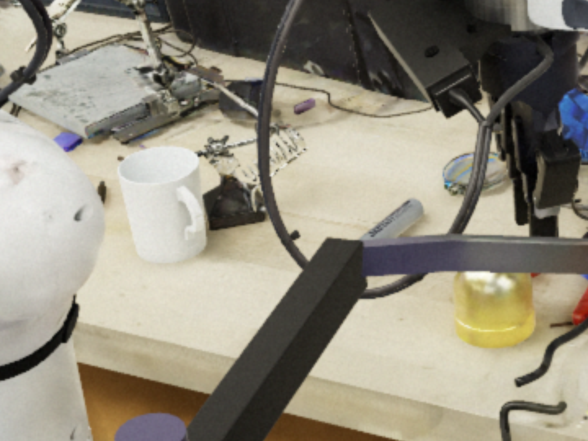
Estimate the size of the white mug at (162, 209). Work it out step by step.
True size ≈ 10.7 cm
Edge pixels: (156, 147), (167, 262)
Size in the image = √((167 − 156)² + (262 − 147)²) = 116 px
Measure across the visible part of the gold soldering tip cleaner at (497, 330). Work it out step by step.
True size ≈ 6.4 cm
Edge pixels: (455, 333), (533, 328)
Size in the image = √((533 − 455)² + (333 − 328)²) = 78 px
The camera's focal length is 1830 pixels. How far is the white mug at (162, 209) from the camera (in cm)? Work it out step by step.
Depth = focal length × true size / size in the image = 1830 × 10.7 / 116 = 168.8 cm
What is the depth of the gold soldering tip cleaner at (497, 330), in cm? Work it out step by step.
Depth = focal length × true size / size in the image = 1830 × 6.4 / 78 = 150.2 cm
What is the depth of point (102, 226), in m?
1.045
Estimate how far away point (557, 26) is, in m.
1.260
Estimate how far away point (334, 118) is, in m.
1.876
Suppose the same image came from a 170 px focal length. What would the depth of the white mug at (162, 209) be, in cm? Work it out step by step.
Depth = focal length × true size / size in the image = 170 × 10.7 / 116 = 15.7 cm
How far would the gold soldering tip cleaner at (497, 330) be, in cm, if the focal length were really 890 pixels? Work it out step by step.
Depth = focal length × true size / size in the image = 890 × 6.4 / 78 = 73.0 cm
